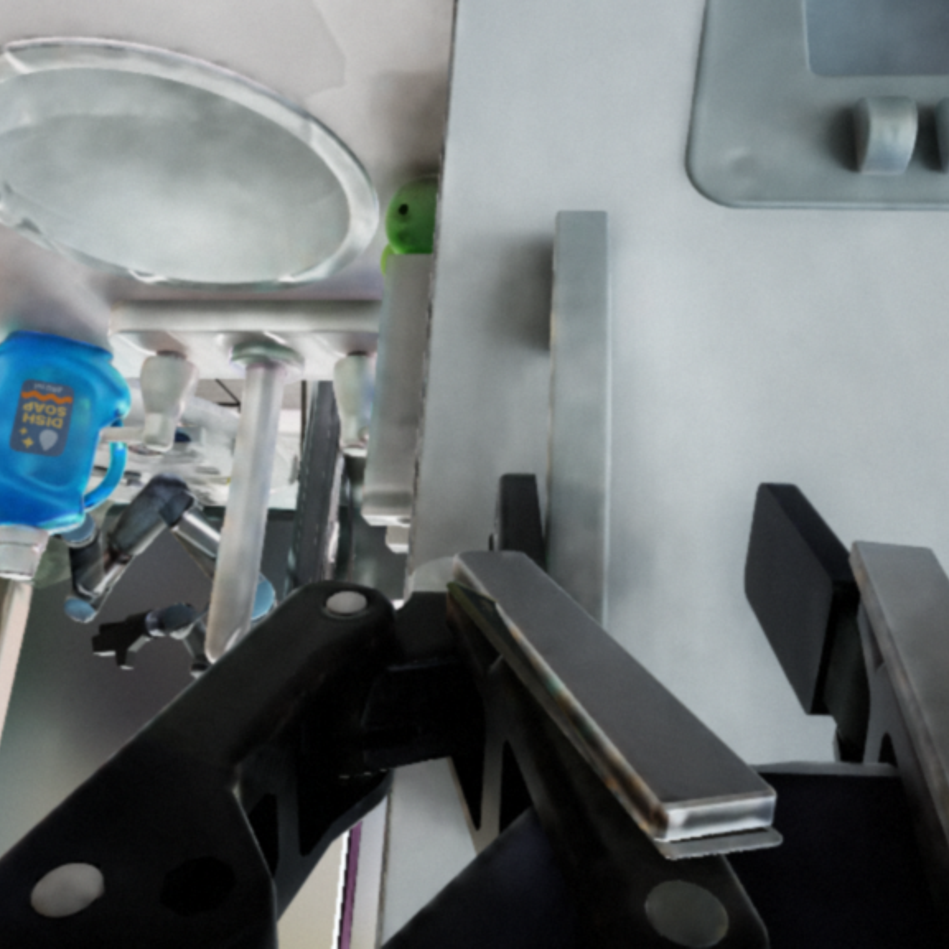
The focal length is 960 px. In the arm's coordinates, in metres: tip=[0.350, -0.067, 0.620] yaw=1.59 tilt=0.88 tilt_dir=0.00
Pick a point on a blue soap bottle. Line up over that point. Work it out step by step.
Blue soap bottle: at (55, 406)
Where the gripper would land: above the picture
Error right in the picture ≈ -0.250 m
Error up in the picture ≈ -0.302 m
Picture right, in the arm's axes = (cos(yaw), sin(yaw)) = (cos(1.59), sin(1.59)) = (-0.019, 1.000)
Picture up, in the arm's axes = (-sin(yaw), cos(yaw)) = (-1.000, -0.019)
Move = error right * picture right + error up * picture up = -0.250 * (-0.019, 1.000) + (-0.302) * (-1.000, -0.019) = (0.307, -0.244) m
Goal = tip + move = (0.350, -0.067) + (0.307, -0.244) = (0.657, -0.311) m
Distance to move = sqrt(0.307^2 + (-0.244)^2) = 0.392 m
Lined up already (within 0.02 m)? 0.392 >= 0.02, so no
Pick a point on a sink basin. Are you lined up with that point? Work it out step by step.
Sink basin: at (81, 185)
Where the gripper would land: above the picture
Error right in the picture ≈ -0.210 m
Error up in the picture ≈ -0.197 m
Picture right, in the arm's axes = (cos(yaw), sin(yaw)) = (cos(1.59), sin(1.59)) = (-0.019, 1.000)
Picture up, in the arm's axes = (-sin(yaw), cos(yaw)) = (-1.000, -0.019)
Move = error right * picture right + error up * picture up = -0.210 * (-0.019, 1.000) + (-0.197) * (-1.000, -0.019) = (0.201, -0.206) m
Goal = tip + move = (0.350, -0.067) + (0.201, -0.206) = (0.551, -0.273) m
Distance to move = sqrt(0.201^2 + (-0.206)^2) = 0.288 m
Lined up (within 0.02 m)? 0.288 >= 0.02, so no
